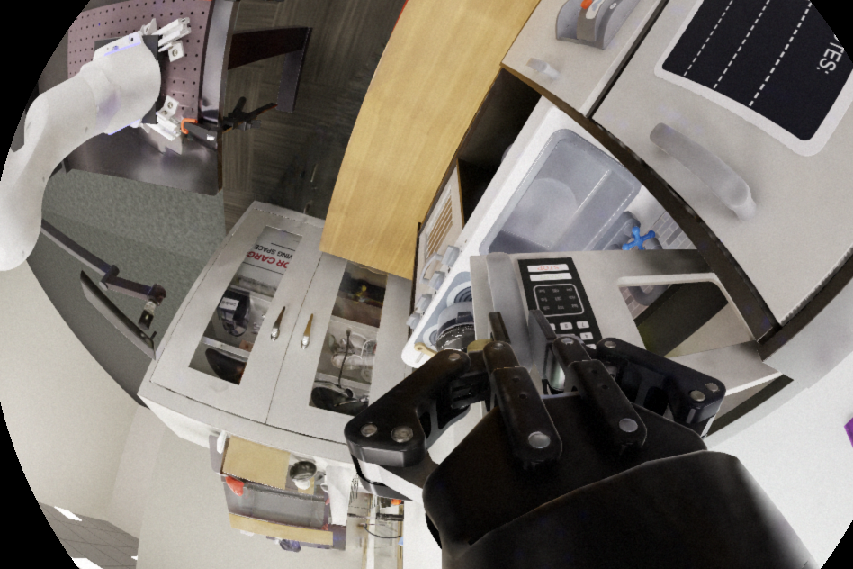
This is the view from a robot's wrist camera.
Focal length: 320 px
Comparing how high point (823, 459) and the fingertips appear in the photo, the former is lower.
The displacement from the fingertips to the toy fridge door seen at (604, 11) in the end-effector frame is 14.8 centimetres to the right, 30.5 centimetres up and 17.4 centimetres forward.
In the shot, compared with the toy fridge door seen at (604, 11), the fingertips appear lower.
